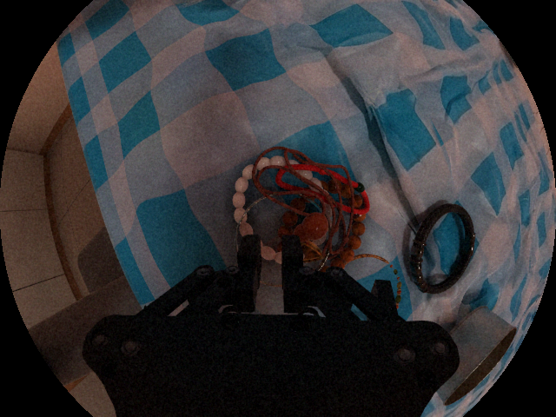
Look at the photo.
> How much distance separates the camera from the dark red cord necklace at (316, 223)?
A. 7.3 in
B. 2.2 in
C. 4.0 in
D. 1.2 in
C
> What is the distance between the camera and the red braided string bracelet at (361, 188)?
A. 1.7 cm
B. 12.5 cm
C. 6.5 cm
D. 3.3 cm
B
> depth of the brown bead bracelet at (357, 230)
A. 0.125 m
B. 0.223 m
A
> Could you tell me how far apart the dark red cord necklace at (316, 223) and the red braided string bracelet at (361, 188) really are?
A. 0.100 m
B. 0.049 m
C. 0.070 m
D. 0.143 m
B
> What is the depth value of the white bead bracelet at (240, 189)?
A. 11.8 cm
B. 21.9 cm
A
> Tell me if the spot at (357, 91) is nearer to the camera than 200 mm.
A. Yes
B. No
A
